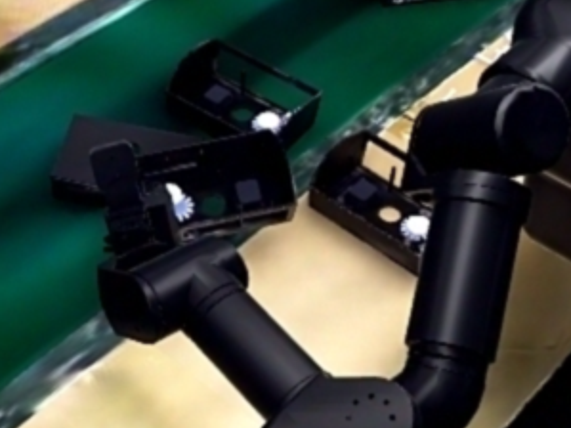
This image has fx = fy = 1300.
**Farther one, the surface at x=109, y=386 or the surface at x=495, y=283?**
The surface at x=109, y=386

**Farther one, the surface at x=323, y=398 or the surface at x=233, y=222?**
The surface at x=233, y=222

**Farther one, the surface at x=459, y=268 or the surface at x=426, y=48?**
The surface at x=426, y=48

**Compute the depth of the surface at x=317, y=29 in camera coordinates. (in meters)**
2.09 meters

**Say how far the surface at x=109, y=386 is from the surface at x=317, y=29. (in meters)**
0.76 meters

